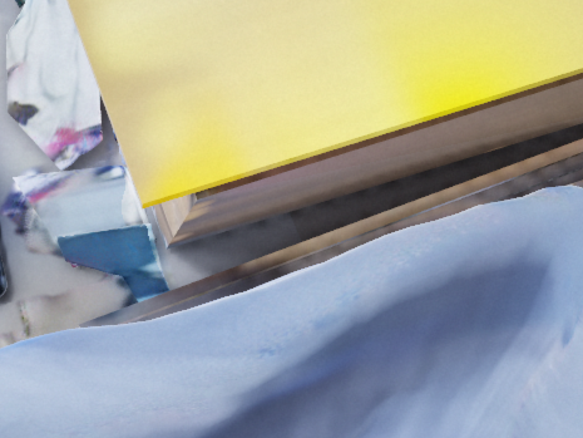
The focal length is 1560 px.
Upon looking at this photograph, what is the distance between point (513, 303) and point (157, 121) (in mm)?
276

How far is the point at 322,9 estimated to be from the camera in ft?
3.467

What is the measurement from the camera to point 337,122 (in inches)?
39.89

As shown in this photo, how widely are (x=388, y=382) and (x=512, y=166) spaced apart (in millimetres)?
203

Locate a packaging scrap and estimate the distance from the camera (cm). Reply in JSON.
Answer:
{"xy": [107, 200], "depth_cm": 117.9}

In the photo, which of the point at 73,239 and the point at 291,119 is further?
the point at 73,239

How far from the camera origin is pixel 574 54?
3.437 feet

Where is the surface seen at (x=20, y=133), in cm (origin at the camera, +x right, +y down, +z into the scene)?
(-20.8, -6.6, 120.5)

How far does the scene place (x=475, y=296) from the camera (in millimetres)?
1052

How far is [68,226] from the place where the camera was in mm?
1165

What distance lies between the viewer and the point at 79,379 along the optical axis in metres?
0.973

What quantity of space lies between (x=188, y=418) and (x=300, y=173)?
177mm

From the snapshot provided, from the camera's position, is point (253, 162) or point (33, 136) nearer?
point (253, 162)

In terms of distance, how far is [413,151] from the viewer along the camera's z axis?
43.34 inches

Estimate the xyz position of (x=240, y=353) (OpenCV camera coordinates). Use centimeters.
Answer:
(-3.2, 8.4, 98.2)

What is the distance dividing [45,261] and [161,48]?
0.209 metres

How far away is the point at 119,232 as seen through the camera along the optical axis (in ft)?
3.815
